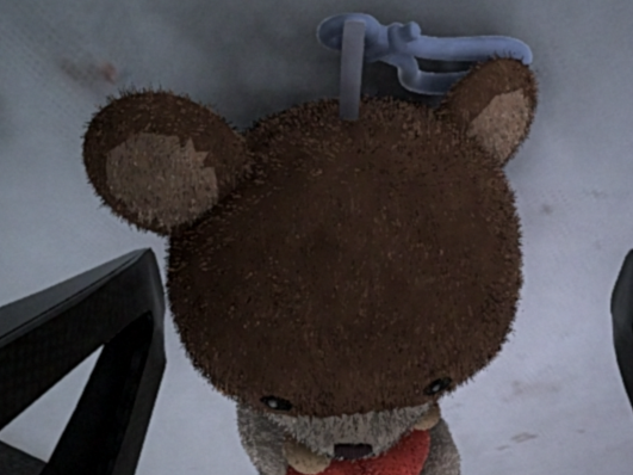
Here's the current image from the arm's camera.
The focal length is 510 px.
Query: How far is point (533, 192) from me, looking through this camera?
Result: Roughly 12.2 centimetres
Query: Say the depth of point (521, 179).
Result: Roughly 11.9 centimetres
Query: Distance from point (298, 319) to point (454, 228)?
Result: Roughly 2.6 centimetres
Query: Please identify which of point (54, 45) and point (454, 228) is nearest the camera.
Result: Point (454, 228)
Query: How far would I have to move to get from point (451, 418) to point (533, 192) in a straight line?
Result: Roughly 9.9 centimetres
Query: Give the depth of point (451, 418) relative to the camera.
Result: Roughly 18.5 centimetres
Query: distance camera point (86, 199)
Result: Roughly 12.7 centimetres
